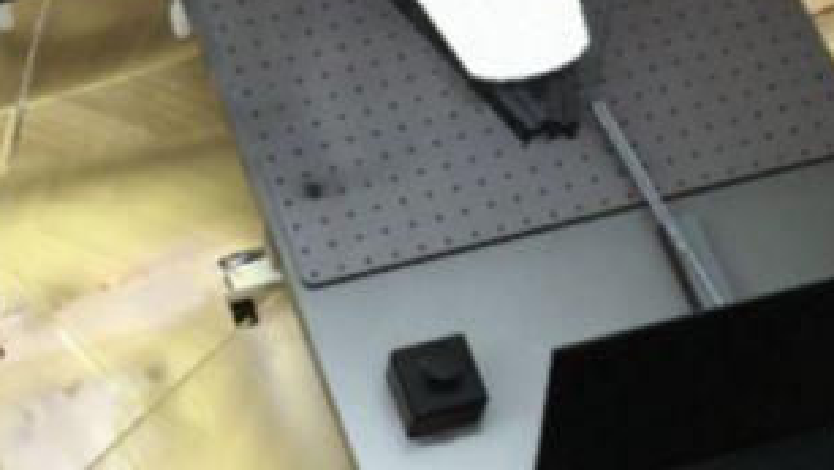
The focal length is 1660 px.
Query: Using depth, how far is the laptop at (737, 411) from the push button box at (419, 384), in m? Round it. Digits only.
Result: 0.3
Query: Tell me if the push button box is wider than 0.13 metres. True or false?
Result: False
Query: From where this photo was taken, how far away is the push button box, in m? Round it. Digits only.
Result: 1.6
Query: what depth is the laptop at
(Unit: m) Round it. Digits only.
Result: 1.6
